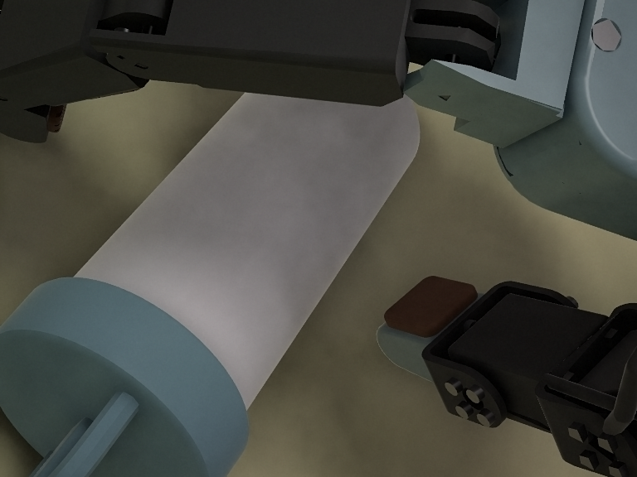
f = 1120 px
The point at (358, 61) lies at roughly 17.2 centimeters from the camera.
Looking through the camera, the point at (459, 472) is about 29.7 centimeters away.
The point at (30, 394) lies at roughly 22.6 centimeters from the camera.
Weighing the point at (42, 69) against the point at (185, 160) for camera distance, the nearer is the point at (42, 69).
The direct distance between the point at (459, 472) and the point at (331, 316) works out to 5.3 centimeters.
In camera coordinates, the point at (357, 342) has a depth of 29.8 centimeters.
